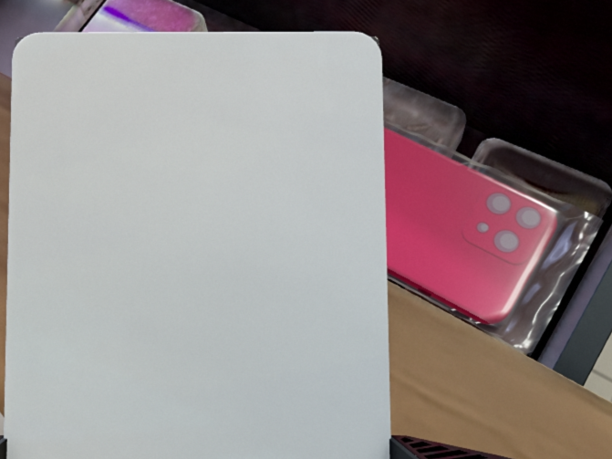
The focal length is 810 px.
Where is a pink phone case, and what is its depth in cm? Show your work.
Position in the image: (465, 217)
Edges: (425, 298), (494, 167)
Size in pixels = √((494 - 425)² + (298 - 167)²) = 148 px
True size ≈ 9.1 cm
Depth = focal length × true size / size in pixels = 810 × 9.1 / 148 = 49.8 cm
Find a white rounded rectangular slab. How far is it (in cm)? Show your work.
Position in the image: (191, 399)
Edges: (7, 287), (387, 287)
Size in pixels = 387 - 7 = 380 px
True size ≈ 8.1 cm
Depth = focal length × true size / size in pixels = 810 × 8.1 / 380 = 17.3 cm
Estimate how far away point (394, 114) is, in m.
0.517
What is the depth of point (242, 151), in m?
0.175
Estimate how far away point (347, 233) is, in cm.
17.3
